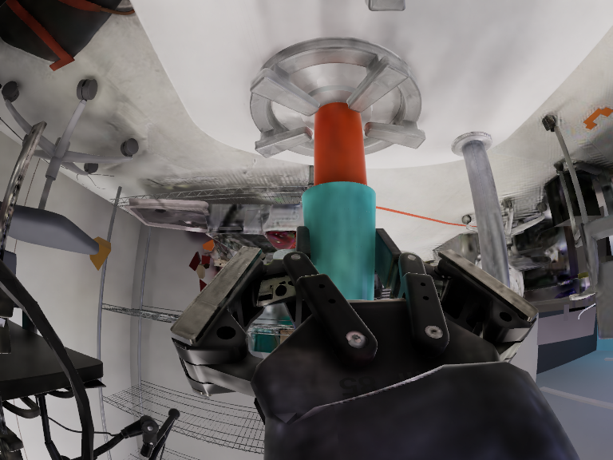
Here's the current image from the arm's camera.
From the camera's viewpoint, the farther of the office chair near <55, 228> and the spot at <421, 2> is the office chair near <55, 228>.
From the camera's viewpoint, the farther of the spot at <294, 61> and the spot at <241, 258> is the spot at <294, 61>.
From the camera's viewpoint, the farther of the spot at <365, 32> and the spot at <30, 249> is the spot at <30, 249>.
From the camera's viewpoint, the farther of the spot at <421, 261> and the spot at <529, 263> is the spot at <529, 263>.
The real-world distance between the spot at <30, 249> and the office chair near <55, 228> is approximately 85 centimeters.
